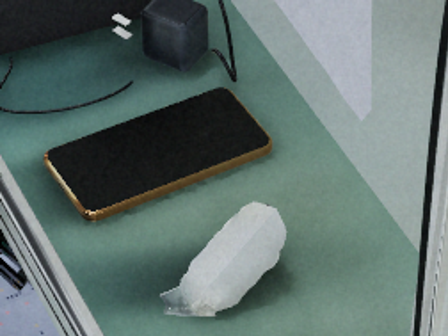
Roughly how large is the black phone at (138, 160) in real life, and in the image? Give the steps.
Physical size ≈ 15.2 cm
Edge pixels: (60, 189), (254, 118)
Apparent size = sqrt((254 - 60)^2 + (189 - 118)^2) = 207 px
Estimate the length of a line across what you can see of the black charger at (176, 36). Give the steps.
Physical size ≈ 4.9 cm
Edge pixels: (142, 36), (208, 36)
Apparent size = 208 - 142 = 66 px
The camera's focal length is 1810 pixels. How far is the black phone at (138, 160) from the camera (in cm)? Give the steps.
Distance from the camera = focal length * physical size / apparent size = 1810 * 15.2 / 207 = 132.9 cm
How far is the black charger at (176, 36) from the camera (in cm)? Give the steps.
Distance from the camera = focal length * physical size / apparent size = 1810 * 4.9 / 66 = 134.4 cm
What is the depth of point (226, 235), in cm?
119.9
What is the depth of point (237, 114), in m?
1.328
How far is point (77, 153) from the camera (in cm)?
128.8
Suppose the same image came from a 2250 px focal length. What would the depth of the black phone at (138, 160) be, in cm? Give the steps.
Distance from the camera = focal length * physical size / apparent size = 2250 * 15.2 / 207 = 165.2 cm
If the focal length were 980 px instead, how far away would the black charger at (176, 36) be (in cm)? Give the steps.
Distance from the camera = focal length * physical size / apparent size = 980 * 4.9 / 66 = 72.8 cm
